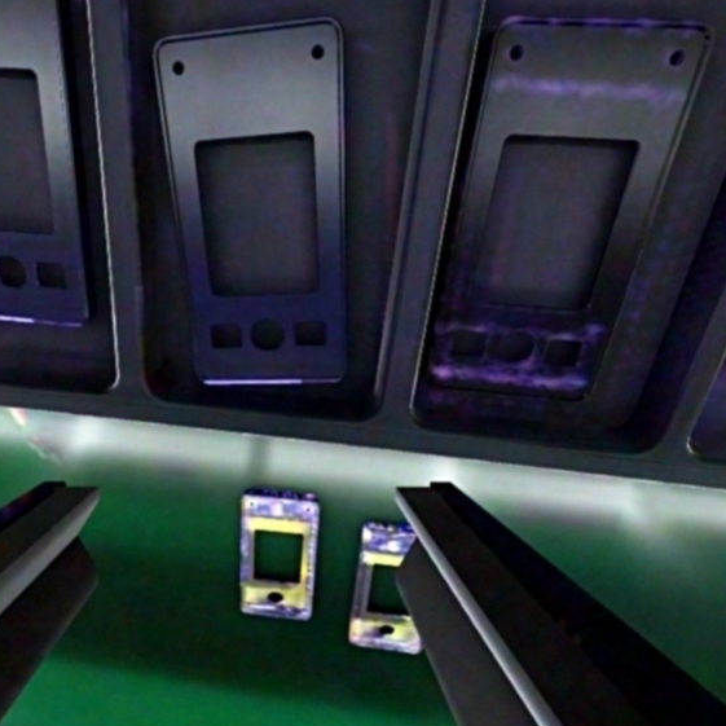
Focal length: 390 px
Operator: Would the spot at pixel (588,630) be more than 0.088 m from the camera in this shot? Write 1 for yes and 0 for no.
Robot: 0
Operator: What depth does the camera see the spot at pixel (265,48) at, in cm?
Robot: 8.9 cm
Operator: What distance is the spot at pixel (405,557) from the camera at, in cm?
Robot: 8.9 cm
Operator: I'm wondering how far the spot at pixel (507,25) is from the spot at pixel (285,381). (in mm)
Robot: 114 mm
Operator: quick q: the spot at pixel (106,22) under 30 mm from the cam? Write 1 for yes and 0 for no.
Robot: 0
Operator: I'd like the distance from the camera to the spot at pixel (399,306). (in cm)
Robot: 11.7 cm
